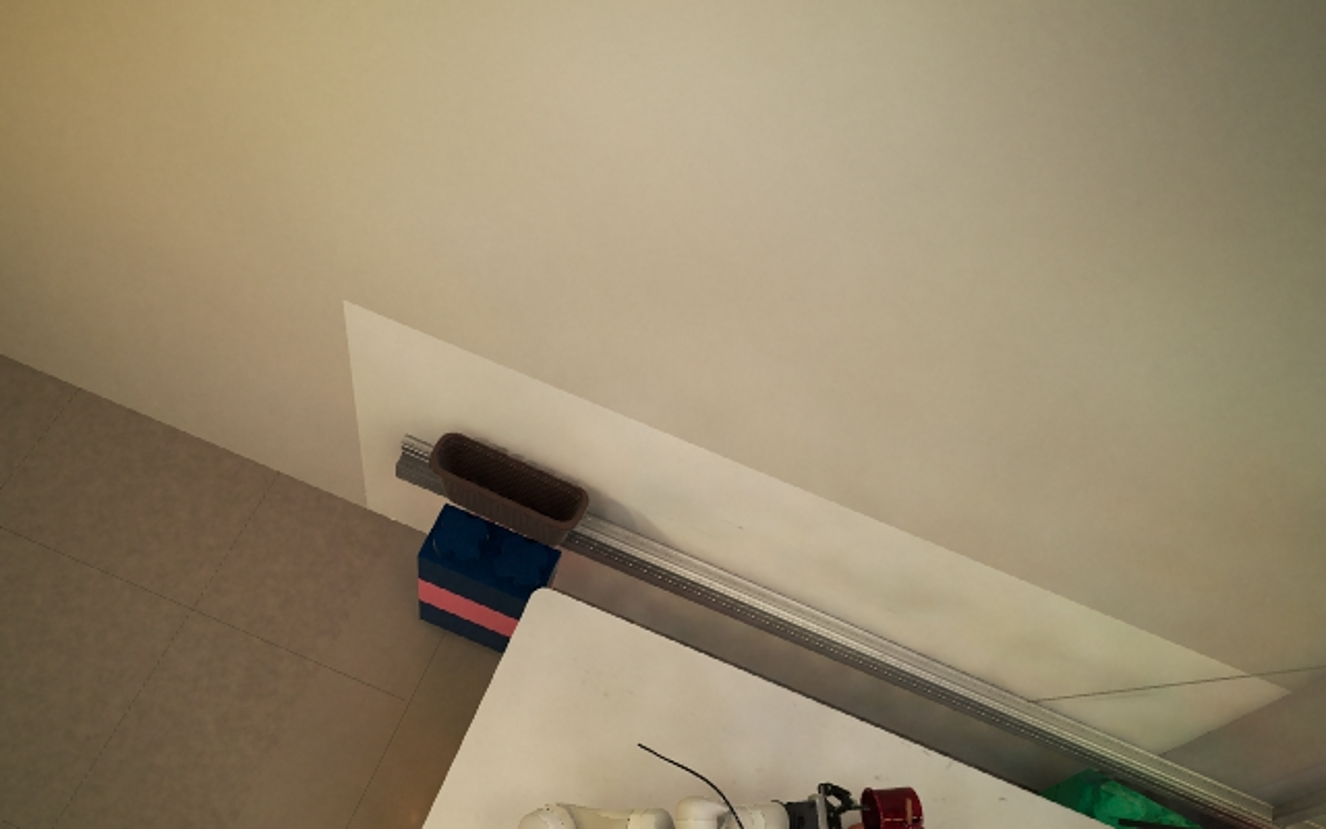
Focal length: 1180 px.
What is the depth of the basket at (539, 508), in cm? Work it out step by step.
Actual size ≈ 35.6 cm
Edges: (430, 456), (579, 523)
Apparent size = sqrt((579 - 430)^2 + (523 - 456)^2) = 163 px
Depth = focal length * actual size / apparent size = 1180 * 35.6 / 163 = 257.7 cm
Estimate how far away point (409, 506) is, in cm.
308.3
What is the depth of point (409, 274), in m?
2.20
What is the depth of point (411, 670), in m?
3.00
